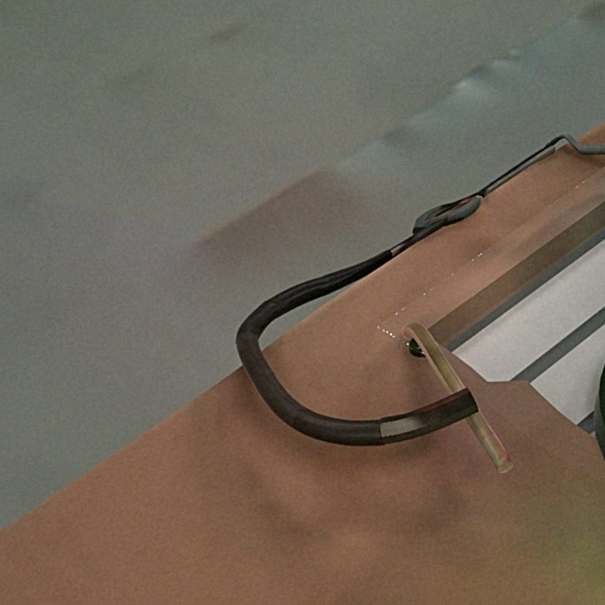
Along the camera's viewing axis, pixel (79, 335) is 171 cm out.
Pixel (96, 544) appears at a camera distance of 56 cm.
Along the camera's viewing axis, pixel (466, 516) is 57 cm out.
In this image, the depth of pixel (42, 383) is roughly 164 cm.
The distance between the lens and pixel (413, 600) is 54 cm.
Along the camera's viewing axis, pixel (254, 347) is 61 cm out.
Pixel (42, 383) and pixel (96, 544) sit about 111 cm from each other.
